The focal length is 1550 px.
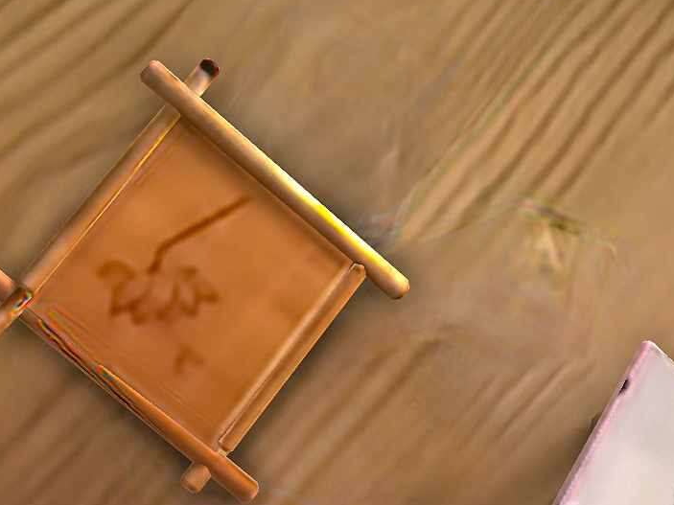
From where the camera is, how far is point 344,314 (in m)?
0.41

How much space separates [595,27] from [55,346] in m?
0.17

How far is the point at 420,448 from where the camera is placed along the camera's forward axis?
40.0 cm

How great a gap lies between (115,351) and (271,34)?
99mm

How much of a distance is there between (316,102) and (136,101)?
0.159 ft

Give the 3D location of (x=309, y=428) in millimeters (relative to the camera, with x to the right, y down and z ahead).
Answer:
(-7, 45, 400)

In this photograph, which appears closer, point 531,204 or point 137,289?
point 137,289

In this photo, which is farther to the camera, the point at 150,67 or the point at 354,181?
the point at 354,181

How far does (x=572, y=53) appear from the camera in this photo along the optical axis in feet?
1.39

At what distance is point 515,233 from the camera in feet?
1.35

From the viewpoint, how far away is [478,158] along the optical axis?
0.42 meters

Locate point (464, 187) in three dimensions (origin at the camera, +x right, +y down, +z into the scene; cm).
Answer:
(3.4, -1.7, 41.4)

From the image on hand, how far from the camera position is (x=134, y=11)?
42.0cm

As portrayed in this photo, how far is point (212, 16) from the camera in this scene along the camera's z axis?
421mm

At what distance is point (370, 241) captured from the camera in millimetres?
410

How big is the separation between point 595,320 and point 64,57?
15.8 cm
